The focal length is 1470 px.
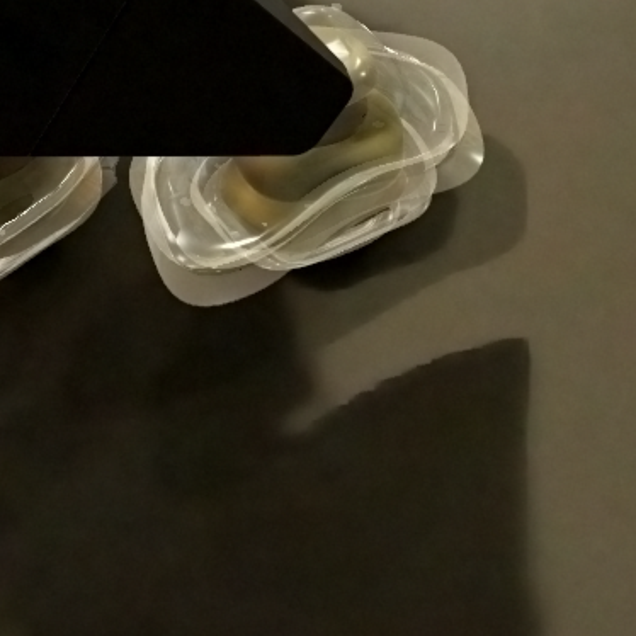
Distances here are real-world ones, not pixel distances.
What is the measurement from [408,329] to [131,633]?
0.05 meters

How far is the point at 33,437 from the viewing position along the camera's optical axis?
0.20 metres

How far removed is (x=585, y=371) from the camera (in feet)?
0.61

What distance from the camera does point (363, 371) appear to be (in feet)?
0.64

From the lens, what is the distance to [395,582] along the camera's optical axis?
6.71 inches

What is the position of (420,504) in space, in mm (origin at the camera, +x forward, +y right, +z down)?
(177, 12, 22)

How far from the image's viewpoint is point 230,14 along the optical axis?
142 millimetres

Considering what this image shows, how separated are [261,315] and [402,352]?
0.02 m

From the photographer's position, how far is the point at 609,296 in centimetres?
19.4

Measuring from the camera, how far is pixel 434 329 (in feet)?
0.65

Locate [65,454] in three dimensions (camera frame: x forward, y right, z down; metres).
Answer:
(0.195, -0.033, 0.018)

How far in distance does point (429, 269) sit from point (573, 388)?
3.0 cm

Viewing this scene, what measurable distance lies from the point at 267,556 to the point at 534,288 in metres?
0.05

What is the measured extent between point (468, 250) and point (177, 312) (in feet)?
0.14

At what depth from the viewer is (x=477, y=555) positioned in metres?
0.17

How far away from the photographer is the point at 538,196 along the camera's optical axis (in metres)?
0.21

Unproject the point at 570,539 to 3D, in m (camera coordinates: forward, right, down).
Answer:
(0.169, 0.029, 0.025)
